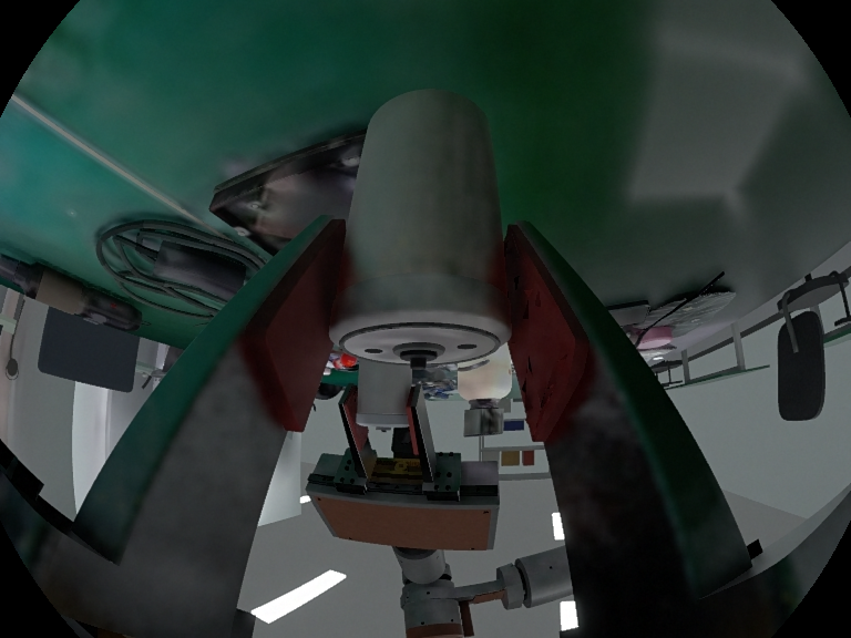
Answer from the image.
(1) Could you tell me how far to the left or right the power adapter at [225, 278] is from the fingers?
1: left 17 cm
2: right 17 cm
Solution: 1
(2) remaining end effector advance to the power adapter at [225, 278]?
1: 13 cm
2: 28 cm
3: 58 cm
4: 6 cm
Solution: 1
